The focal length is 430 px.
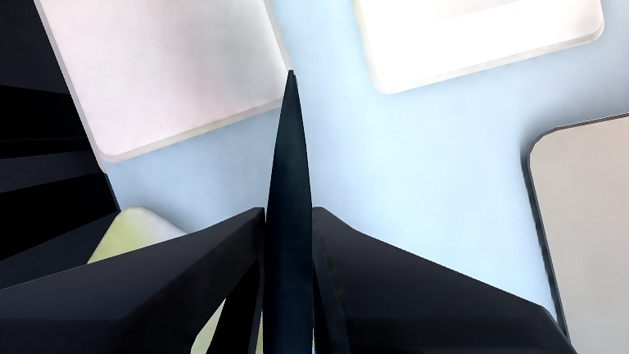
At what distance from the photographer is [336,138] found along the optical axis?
167mm

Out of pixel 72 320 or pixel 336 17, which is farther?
pixel 336 17

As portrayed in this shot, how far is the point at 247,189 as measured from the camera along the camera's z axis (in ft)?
0.554

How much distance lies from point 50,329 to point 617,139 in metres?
0.165

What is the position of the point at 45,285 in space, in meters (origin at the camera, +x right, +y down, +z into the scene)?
(-0.028, 0.011, 0.046)

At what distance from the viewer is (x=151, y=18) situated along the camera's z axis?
0.157 meters

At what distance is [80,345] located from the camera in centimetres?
3.4

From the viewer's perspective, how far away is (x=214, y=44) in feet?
0.520

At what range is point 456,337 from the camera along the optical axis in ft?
0.114

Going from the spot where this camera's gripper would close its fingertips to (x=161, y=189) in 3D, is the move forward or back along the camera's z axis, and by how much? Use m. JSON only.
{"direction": "forward", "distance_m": 0.055}

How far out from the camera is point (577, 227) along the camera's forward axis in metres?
0.157

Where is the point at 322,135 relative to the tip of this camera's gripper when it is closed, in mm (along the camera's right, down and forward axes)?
(10, -30, 53)

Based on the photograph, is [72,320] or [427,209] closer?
[72,320]

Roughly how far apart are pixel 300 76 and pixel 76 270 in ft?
0.411

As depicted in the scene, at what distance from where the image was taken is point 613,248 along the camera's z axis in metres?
0.153

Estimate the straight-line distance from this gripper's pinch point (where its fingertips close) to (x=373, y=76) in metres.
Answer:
0.076

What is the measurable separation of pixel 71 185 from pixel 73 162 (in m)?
0.235

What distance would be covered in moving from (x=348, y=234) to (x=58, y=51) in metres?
0.145

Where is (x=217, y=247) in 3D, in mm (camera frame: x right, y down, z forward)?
(-14, 11, 64)

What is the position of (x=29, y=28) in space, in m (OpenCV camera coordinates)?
(-0.412, -0.215, 0.626)

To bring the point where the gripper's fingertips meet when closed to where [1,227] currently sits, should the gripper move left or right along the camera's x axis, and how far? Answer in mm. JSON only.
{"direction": "left", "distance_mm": 237}

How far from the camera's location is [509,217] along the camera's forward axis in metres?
0.170

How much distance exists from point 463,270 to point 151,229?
12.2cm

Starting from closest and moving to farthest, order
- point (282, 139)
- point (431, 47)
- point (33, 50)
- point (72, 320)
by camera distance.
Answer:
1. point (72, 320)
2. point (282, 139)
3. point (431, 47)
4. point (33, 50)

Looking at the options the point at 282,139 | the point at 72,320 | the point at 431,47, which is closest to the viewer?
the point at 72,320

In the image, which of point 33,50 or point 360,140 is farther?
point 33,50

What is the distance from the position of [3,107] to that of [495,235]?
41.2cm
